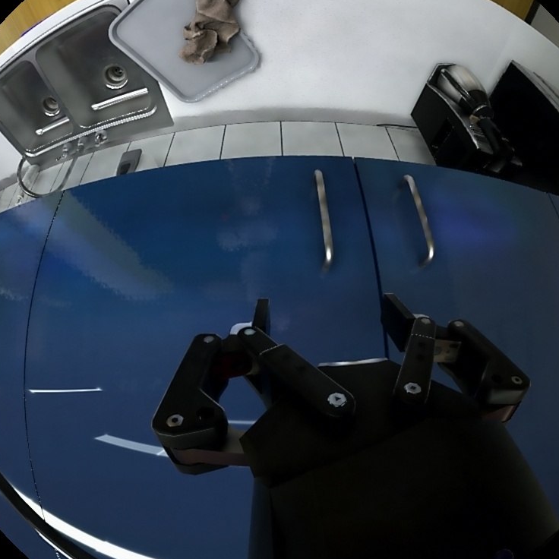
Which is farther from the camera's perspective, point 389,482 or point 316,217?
point 316,217

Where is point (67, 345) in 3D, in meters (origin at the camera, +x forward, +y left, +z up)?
(0.221, 0.242, -0.076)

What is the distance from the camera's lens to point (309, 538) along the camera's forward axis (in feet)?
0.089

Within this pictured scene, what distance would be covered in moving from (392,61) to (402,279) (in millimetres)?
779

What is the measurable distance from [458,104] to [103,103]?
1.300 m

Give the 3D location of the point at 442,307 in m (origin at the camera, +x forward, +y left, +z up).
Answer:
(0.232, -0.169, -0.029)

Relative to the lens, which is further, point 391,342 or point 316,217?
point 316,217

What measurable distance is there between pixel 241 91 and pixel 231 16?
0.961ft

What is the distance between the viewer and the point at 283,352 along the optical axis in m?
0.095

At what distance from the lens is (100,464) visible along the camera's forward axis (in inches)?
7.08

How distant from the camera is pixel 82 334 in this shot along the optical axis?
22.6cm

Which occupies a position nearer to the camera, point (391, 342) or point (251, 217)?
point (391, 342)

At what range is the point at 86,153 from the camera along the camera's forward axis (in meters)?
0.830

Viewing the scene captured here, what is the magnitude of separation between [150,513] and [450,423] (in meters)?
0.296

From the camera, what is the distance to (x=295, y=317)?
9.11 inches

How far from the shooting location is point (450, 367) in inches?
4.37

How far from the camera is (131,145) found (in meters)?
0.823
